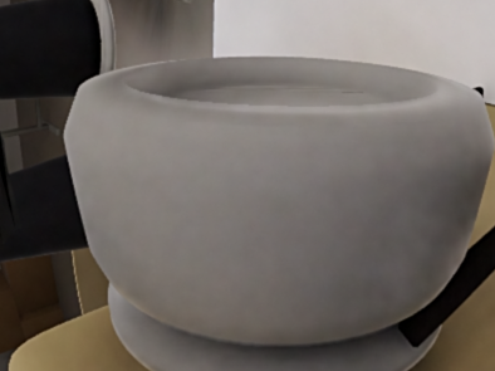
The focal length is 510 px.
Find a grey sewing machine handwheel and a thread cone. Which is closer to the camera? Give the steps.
Grey sewing machine handwheel: pixel (278, 176), depth ≈ 5.8 cm
Thread cone: pixel (55, 40), depth ≈ 24.5 cm
Compare the depths: 5.8 < 24.5
Closer to the camera: grey sewing machine handwheel
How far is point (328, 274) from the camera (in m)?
0.064
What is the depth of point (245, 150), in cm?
5.8
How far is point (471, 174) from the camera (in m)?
0.070
